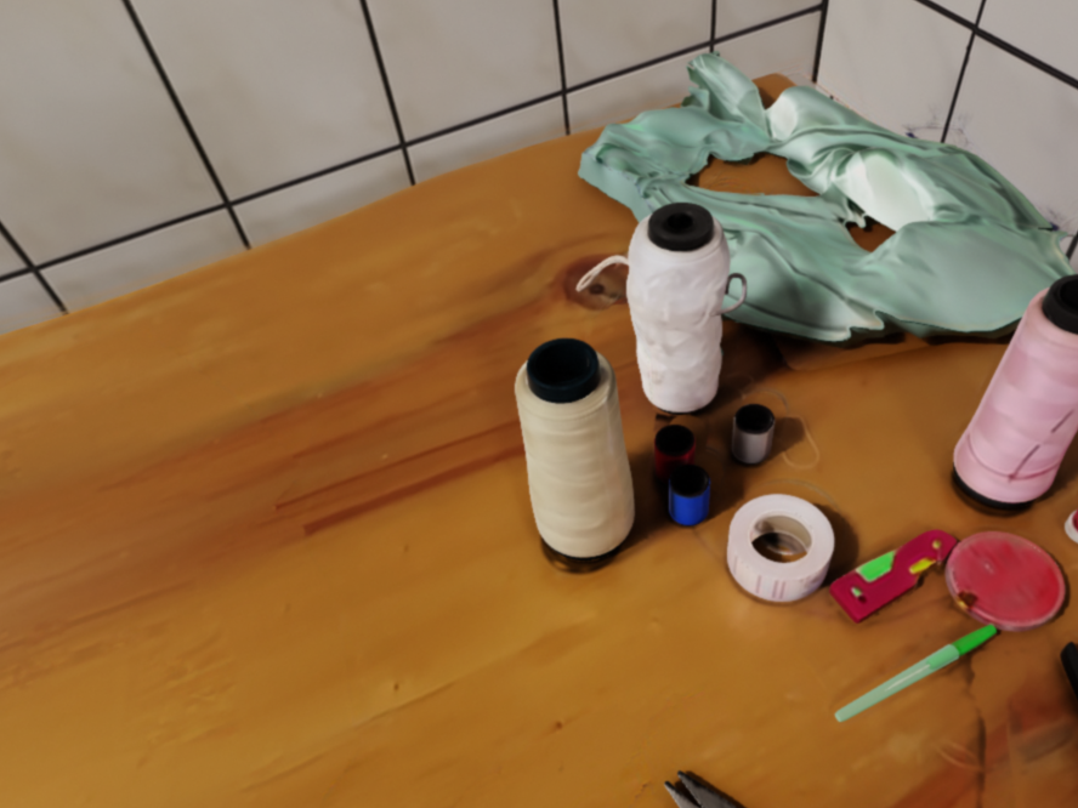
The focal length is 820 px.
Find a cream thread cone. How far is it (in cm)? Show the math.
Pixel: (597, 466)
Edge pixels: (525, 457), (623, 441)
Apparent size = √((623 - 525)² + (457 - 441)²) = 99 px
True size ≈ 4.9 cm
Distance from the camera = focal length · true size / apparent size = 820 · 4.9 / 99 = 40.6 cm
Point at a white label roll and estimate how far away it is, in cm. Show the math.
Pixel: (776, 579)
Edge pixels: (773, 600), (787, 495)
Apparent size = √((787 - 773)² + (600 - 495)²) = 106 px
True size ≈ 5.7 cm
Distance from the camera = focal length · true size / apparent size = 820 · 5.7 / 106 = 44.1 cm
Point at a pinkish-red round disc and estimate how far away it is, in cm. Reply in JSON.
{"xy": [1004, 599], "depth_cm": 41.1}
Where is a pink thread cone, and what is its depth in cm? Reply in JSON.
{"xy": [1023, 432], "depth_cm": 40.7}
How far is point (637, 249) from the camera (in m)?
0.425
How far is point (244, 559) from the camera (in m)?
0.477
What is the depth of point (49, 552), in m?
0.493
